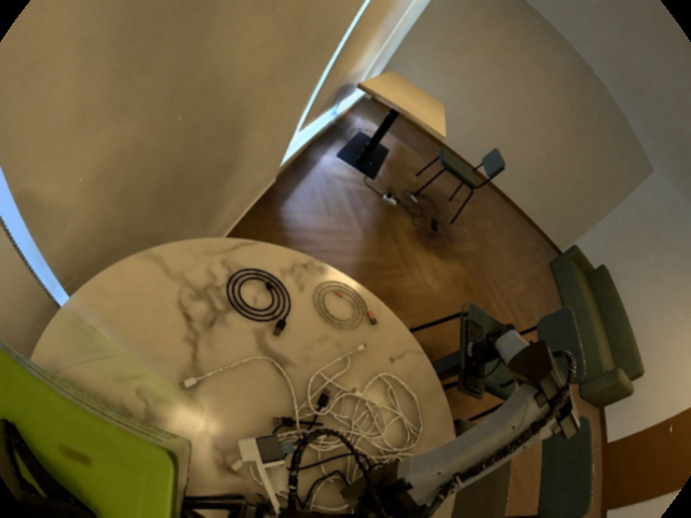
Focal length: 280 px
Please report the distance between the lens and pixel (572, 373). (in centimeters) 21.3
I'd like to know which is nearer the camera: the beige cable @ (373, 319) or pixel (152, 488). pixel (152, 488)
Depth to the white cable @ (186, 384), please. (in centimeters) 33.0
